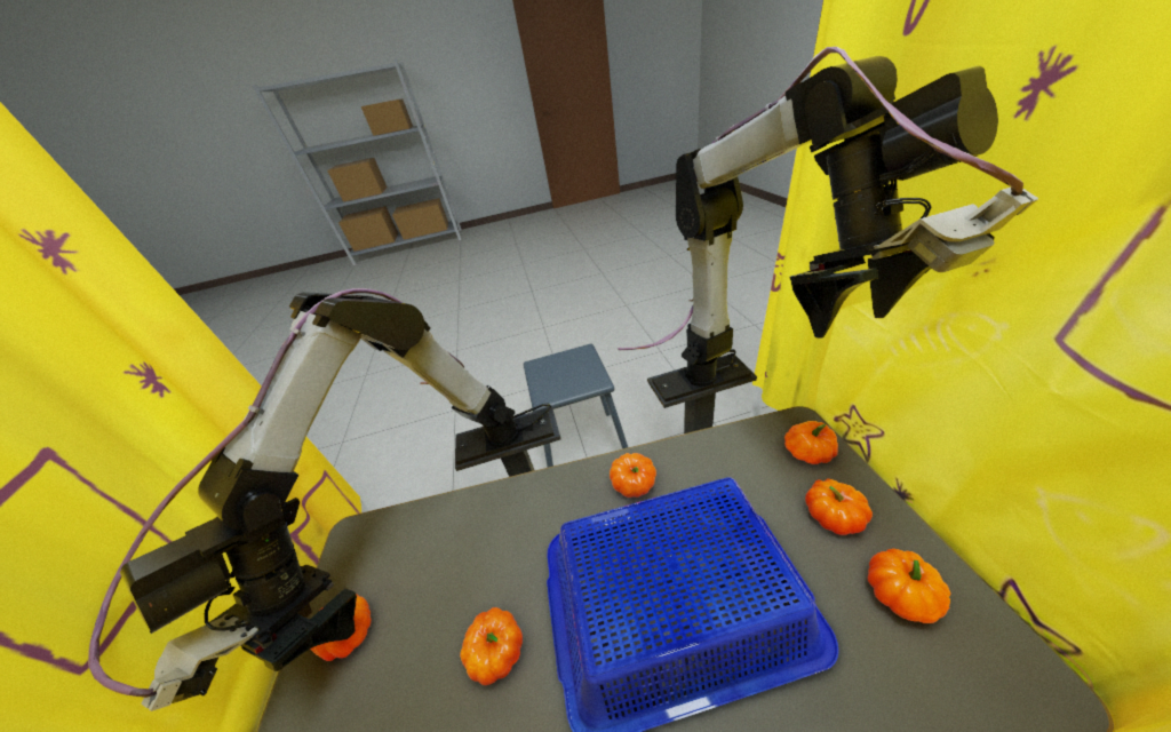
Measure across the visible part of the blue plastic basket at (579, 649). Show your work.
Actual size ≈ 33.2 cm
Opposite edges: (553, 640), (797, 572)
Size in pixels = sqrt((797 - 553)^2 + (640 - 572)^2) = 253 px
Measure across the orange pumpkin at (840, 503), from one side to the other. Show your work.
Actual size ≈ 7.9 cm
Opposite edges: (823, 528), (852, 487)
Size in pixels = sqrt((852 - 823)^2 + (528 - 487)^2) = 50 px
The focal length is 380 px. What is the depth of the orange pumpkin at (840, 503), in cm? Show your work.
Depth = focal length * actual size / size in pixels = 380 * 7.9 / 50 = 60.0 cm
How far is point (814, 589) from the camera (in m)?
0.52
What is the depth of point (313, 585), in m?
0.49
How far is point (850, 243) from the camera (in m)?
0.42
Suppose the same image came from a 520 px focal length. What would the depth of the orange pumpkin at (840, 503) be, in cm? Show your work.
Depth = focal length * actual size / size in pixels = 520 * 7.9 / 50 = 82.2 cm
